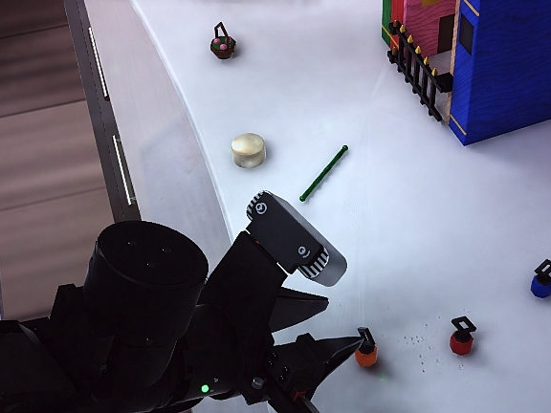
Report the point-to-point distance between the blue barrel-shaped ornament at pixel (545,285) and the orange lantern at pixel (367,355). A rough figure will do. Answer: About 0.15 m.
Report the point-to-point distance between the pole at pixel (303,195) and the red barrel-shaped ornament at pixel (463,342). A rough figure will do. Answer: About 0.20 m.
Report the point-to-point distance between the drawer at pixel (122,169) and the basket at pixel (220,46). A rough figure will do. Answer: About 0.53 m.
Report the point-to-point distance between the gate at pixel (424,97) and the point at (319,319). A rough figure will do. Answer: About 0.26 m.
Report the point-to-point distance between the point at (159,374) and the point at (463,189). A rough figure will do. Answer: About 0.40 m.
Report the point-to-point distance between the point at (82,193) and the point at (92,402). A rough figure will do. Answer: About 1.54 m.
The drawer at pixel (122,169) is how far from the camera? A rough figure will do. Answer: About 1.52 m.
